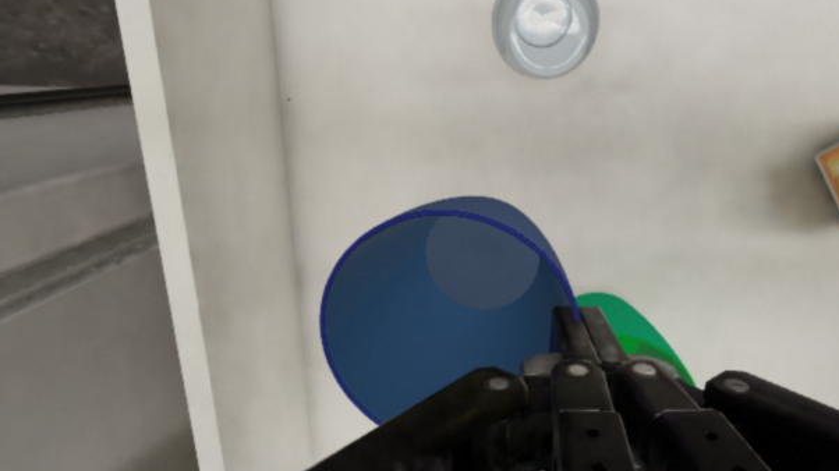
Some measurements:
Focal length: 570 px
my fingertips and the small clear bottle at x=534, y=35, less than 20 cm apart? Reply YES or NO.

YES

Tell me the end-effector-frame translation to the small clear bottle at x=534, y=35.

1.2 cm left, 8.5 cm up, 2.1 cm forward

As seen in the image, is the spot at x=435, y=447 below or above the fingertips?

below

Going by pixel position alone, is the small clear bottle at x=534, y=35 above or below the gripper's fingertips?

above

